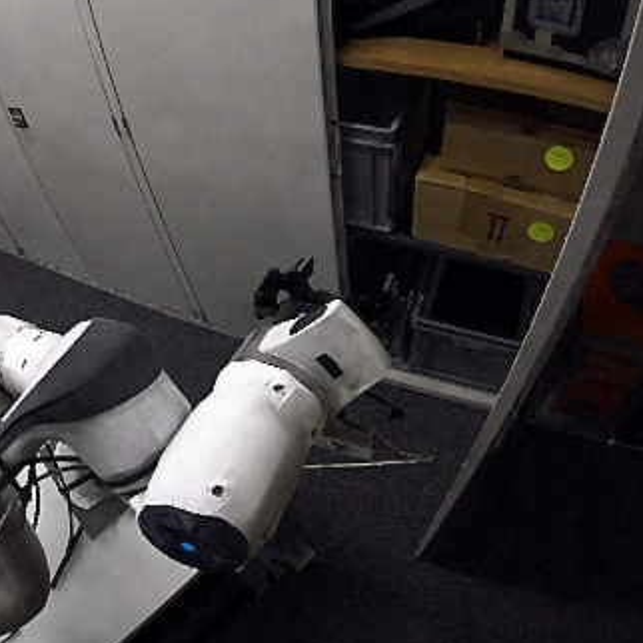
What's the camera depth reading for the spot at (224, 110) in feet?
Around 3.4 ft.
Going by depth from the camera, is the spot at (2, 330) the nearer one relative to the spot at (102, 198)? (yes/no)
Yes.
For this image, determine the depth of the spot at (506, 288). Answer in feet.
The spot at (506, 288) sits about 6.2 ft away.
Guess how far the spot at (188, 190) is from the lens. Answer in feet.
The spot at (188, 190) sits about 4.4 ft away.
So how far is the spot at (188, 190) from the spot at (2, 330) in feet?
~2.7 ft
